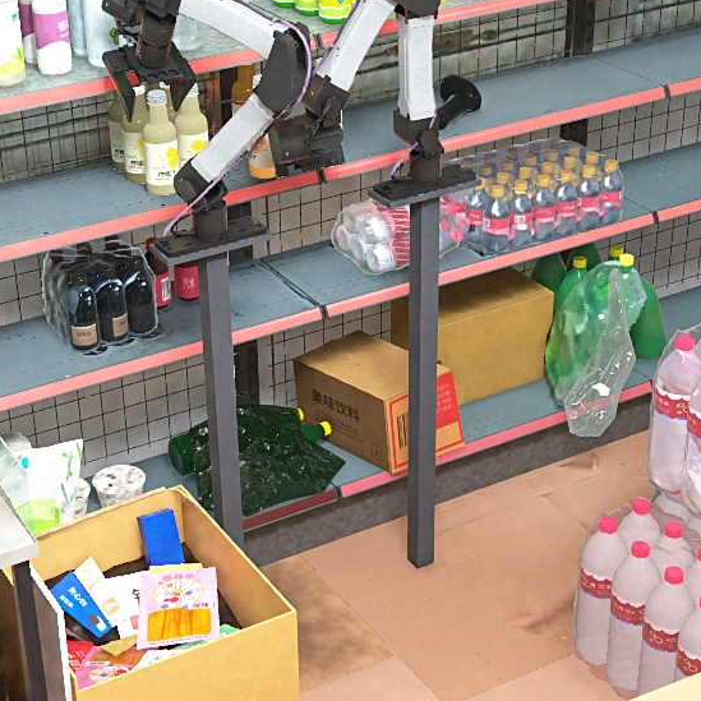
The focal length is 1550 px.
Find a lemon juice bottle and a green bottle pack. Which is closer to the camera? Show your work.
Lemon juice bottle: at (157, 157), depth ≈ 294.2 cm
Green bottle pack: at (586, 377), depth ≈ 358.4 cm
Compare the depths: 294.2 < 358.4
Closer: lemon juice bottle
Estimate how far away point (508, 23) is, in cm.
360.5
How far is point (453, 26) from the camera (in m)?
3.533
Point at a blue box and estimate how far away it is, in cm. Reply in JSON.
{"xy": [169, 552], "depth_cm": 295.1}
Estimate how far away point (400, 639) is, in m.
3.168
